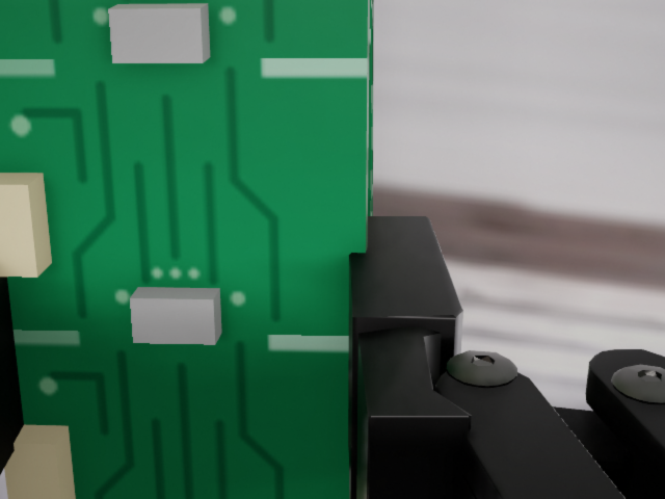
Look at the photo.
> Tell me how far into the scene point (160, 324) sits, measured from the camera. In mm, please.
76
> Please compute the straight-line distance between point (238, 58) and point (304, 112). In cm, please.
0.6
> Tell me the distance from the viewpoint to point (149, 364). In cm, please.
7.9
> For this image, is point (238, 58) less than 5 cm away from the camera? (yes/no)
No
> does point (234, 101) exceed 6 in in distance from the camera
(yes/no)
No
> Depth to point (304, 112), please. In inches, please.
2.8
